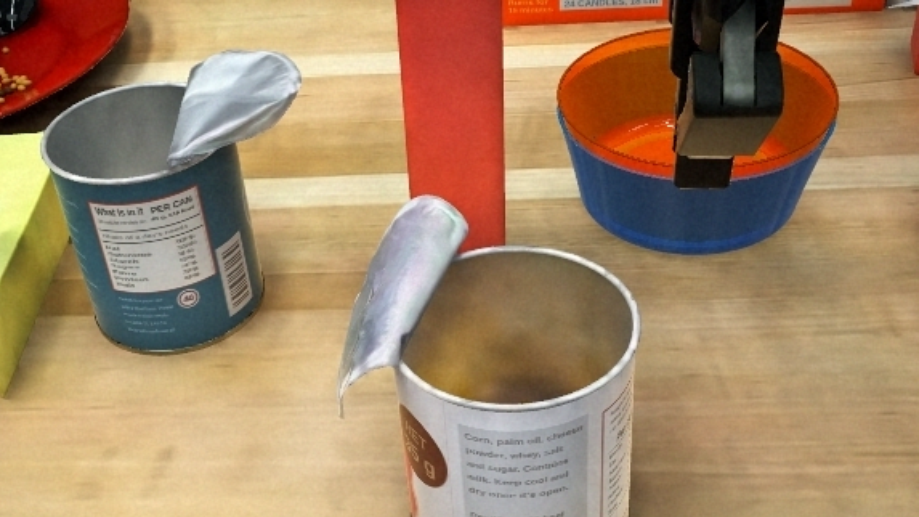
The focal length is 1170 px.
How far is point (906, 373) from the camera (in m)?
0.443
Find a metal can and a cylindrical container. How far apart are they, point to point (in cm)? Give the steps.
Metal can: at (137, 196), depth ~ 43.5 cm
Cylindrical container: at (451, 326), depth ~ 39.2 cm
Difference across the image ~ 12.5 cm
Depth difference = 43.5 - 39.2 = 4.3 cm
Total distance = sqrt(difference across the image**2 + depth difference**2) = sqrt(12.5**2 + 4.3**2) = 13.2 cm
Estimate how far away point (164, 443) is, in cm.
44.4
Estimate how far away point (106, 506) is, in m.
0.422
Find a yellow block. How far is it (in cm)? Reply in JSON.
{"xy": [7, 214], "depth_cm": 51.0}
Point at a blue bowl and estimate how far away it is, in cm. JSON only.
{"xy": [720, 227], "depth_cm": 49.0}
